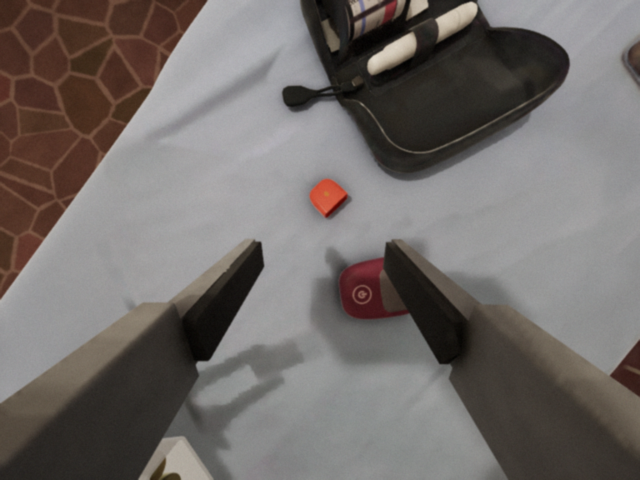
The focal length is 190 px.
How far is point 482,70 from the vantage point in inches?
6.79

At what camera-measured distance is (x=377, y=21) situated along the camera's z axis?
0.153 m

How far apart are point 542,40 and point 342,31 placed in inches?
6.06

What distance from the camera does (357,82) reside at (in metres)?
0.168

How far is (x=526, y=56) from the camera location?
0.160 metres

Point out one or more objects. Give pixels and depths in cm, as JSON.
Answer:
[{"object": "red cap", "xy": [328, 192], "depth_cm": 16.3}, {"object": "test strip vial", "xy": [357, 23], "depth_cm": 14.8}]

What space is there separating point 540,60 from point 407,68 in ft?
0.331

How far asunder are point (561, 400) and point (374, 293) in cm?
15.0

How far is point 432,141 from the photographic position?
0.168 metres

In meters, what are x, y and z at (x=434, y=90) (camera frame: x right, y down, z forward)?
(0.102, -0.133, 0.172)

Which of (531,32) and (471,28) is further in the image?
(471,28)

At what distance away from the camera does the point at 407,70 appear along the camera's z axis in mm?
174

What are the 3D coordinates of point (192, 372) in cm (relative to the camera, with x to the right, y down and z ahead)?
(-2.8, 2.9, 4.3)

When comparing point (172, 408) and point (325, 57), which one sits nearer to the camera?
point (172, 408)

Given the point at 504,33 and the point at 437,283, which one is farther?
the point at 504,33

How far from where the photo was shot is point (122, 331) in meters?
0.031

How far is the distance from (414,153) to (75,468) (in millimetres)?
178

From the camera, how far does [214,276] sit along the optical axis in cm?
5.4
